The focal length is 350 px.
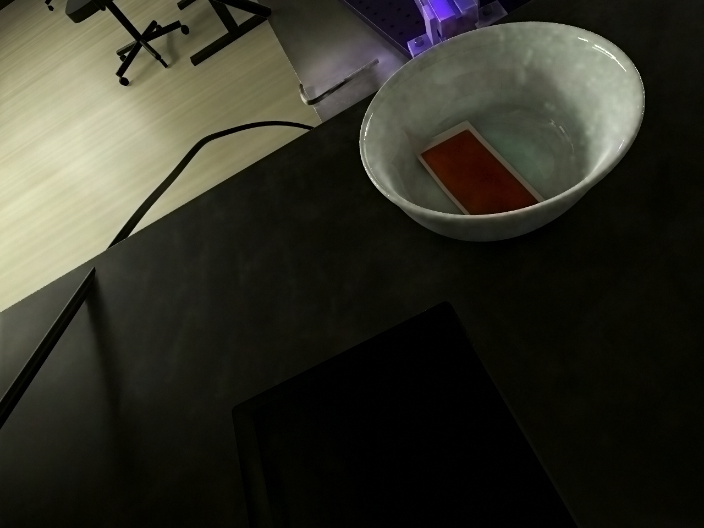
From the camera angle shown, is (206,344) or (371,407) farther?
(371,407)

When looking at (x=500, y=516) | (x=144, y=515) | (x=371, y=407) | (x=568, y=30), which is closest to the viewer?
(x=568, y=30)

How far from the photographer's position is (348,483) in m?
0.381

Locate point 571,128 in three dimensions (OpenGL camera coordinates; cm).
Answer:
(11.4, 7.0, -18.4)

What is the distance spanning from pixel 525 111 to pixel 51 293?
15.13 inches

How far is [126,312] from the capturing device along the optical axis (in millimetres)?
259

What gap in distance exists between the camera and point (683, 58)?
19.6cm

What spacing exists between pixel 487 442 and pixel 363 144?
32.37 inches

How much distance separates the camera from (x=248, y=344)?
0.690 ft

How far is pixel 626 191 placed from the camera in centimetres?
17.5

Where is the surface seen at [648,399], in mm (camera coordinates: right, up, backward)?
(115, -52, -137)

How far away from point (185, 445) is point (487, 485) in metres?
0.776

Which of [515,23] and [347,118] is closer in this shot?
[515,23]

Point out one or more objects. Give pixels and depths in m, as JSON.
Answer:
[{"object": "sauce sachet", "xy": [495, 192], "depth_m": 0.184}, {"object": "white bowl", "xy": [525, 97], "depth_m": 0.199}]

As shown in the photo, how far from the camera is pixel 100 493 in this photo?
200mm

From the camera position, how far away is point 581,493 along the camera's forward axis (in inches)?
5.18

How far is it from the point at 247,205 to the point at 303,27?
0.477 m

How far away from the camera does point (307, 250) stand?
0.744 ft
